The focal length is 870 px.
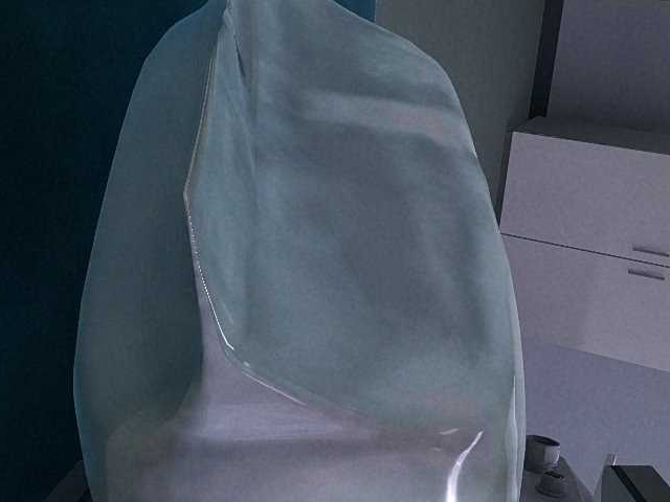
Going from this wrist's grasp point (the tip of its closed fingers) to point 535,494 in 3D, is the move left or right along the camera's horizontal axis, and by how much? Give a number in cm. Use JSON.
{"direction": "right", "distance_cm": 11.1}

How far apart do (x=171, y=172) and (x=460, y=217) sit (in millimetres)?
41

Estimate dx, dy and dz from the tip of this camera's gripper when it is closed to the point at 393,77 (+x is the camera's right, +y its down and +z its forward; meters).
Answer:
(0.006, -0.075, 0.006)

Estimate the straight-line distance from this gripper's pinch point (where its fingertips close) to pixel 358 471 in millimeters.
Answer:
56

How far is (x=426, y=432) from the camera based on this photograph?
95 mm

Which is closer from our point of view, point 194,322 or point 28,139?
point 194,322

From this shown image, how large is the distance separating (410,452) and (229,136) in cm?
4.1

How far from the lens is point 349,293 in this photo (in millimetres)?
101

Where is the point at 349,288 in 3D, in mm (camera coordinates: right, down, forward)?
(2, 4, 102)

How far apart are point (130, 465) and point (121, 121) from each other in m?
0.113

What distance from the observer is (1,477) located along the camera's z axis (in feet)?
0.595

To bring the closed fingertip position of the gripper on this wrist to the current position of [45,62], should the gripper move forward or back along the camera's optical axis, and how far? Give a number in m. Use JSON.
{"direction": "forward", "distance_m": 0.019}

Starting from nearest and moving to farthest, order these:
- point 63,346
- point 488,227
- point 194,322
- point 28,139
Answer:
point 194,322 → point 488,227 → point 28,139 → point 63,346

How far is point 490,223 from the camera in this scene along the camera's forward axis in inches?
4.91

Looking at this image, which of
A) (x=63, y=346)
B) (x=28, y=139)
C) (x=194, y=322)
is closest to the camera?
(x=194, y=322)

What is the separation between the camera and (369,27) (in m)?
0.175

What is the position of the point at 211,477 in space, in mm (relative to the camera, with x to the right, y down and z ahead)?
(-14, 25, 96)

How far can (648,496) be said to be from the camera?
0.127 meters

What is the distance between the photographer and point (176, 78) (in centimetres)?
14.6

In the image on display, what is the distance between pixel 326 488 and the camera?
98 millimetres

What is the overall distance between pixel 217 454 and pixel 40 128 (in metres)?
0.100

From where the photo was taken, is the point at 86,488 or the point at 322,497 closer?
the point at 322,497

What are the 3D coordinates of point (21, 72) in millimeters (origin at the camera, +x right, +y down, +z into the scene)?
(-59, -34, 163)

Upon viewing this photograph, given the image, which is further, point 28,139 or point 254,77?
point 28,139

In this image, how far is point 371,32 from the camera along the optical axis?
0.172 metres

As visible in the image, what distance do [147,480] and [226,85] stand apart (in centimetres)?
4.8

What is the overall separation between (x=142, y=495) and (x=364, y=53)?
0.312ft
